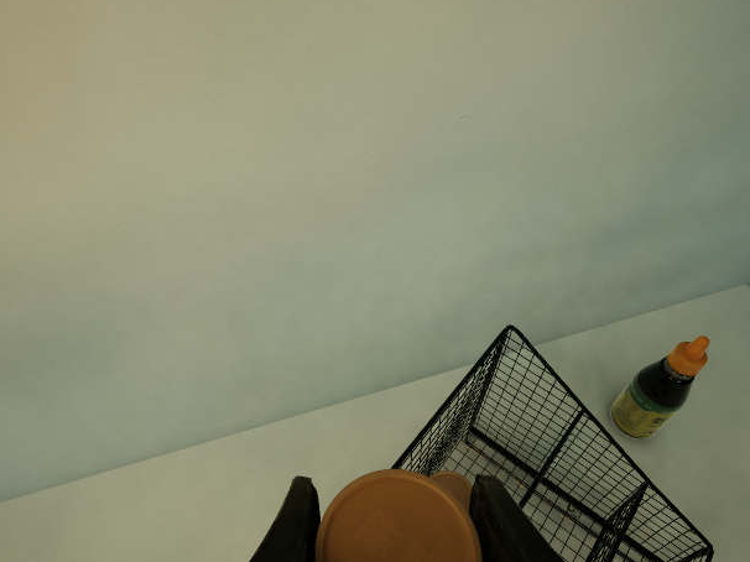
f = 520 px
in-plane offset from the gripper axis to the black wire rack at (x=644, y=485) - right by 24.1cm and down by 23.2cm
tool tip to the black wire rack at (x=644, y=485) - 42.7cm
